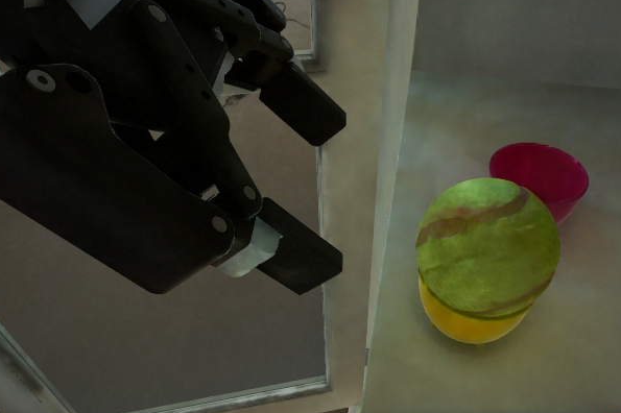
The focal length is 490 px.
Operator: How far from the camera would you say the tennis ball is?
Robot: Somewhere near 7.7in.
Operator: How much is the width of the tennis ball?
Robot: 2.4in
